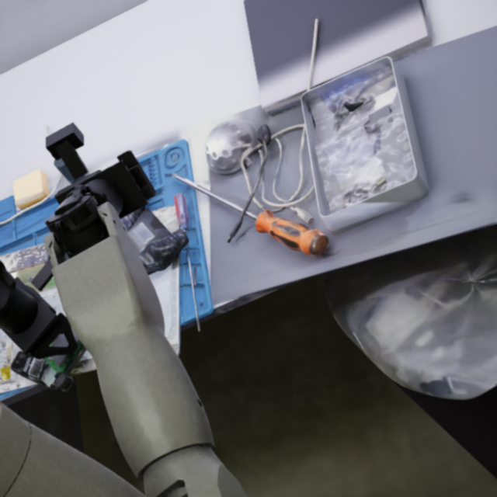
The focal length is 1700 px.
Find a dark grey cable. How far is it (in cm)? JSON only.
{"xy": [262, 132], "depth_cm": 238.3}
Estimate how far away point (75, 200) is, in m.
2.043
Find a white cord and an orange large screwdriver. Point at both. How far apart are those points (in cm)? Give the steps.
White cord: pixel (297, 202), depth ≈ 230.9 cm
Orange large screwdriver: pixel (304, 236), depth ≈ 224.5 cm
Difference in the image plane ≈ 4.7 cm
Depth difference = 230.9 - 224.5 = 6.4 cm
Straight-line distance = √(difference in the image plane² + depth difference²) = √(4.7² + 6.4²) = 7.9 cm
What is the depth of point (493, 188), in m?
2.183
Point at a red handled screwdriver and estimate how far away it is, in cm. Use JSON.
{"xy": [178, 207], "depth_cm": 239.6}
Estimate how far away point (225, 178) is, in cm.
240.8
